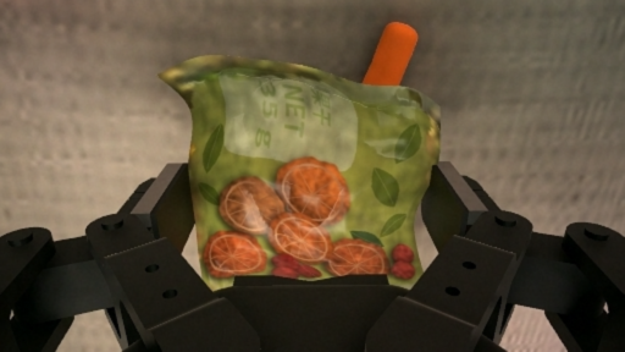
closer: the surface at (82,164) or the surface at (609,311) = surface at (609,311)
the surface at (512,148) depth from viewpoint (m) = 0.20
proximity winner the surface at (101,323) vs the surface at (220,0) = surface at (220,0)
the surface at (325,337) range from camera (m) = 0.07
